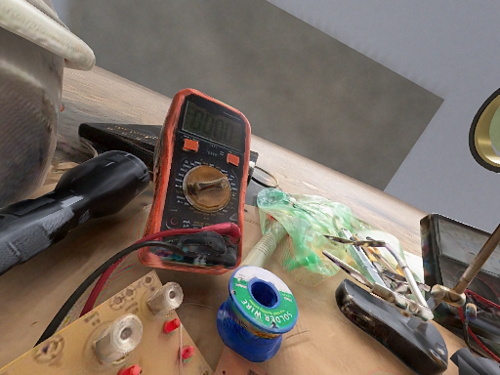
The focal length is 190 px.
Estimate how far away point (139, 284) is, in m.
0.105
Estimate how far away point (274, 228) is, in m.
0.253
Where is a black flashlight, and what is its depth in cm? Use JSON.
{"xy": [97, 194], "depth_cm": 16.8}
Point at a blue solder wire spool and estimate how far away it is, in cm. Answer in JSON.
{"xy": [270, 312], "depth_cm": 13.0}
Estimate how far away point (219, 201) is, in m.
0.168
